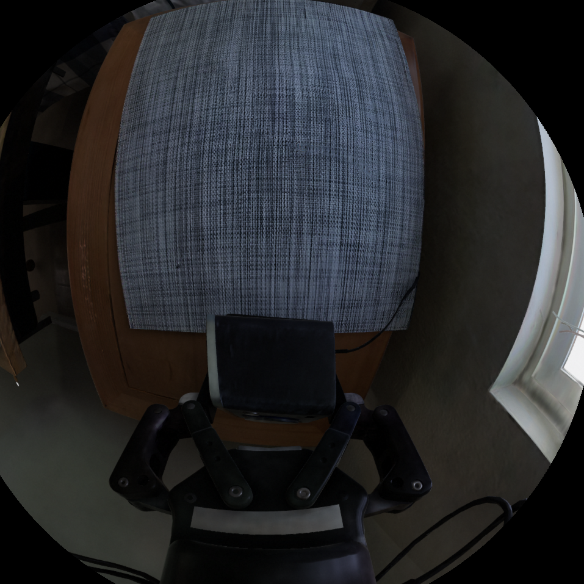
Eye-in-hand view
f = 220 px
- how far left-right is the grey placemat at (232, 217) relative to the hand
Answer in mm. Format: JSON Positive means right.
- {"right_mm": -36}
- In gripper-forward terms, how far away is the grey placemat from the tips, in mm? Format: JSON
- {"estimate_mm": 74}
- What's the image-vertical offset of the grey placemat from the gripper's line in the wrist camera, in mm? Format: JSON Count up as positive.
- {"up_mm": 110}
